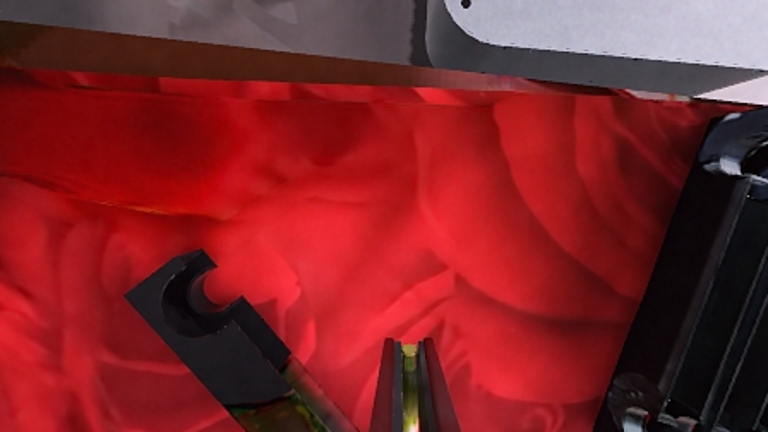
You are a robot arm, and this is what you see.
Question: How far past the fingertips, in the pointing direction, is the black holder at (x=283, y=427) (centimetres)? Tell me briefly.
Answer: 1.6 cm.

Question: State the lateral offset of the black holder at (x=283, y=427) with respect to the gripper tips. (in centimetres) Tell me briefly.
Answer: My estimate is 6.2 cm left.

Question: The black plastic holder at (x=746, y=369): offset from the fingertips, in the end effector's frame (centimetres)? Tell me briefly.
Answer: Move 18.3 cm right, 2.1 cm down and 2.9 cm forward.

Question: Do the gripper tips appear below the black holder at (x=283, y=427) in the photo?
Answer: No.

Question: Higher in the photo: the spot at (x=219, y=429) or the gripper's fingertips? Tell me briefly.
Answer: The gripper's fingertips are higher in the photo.

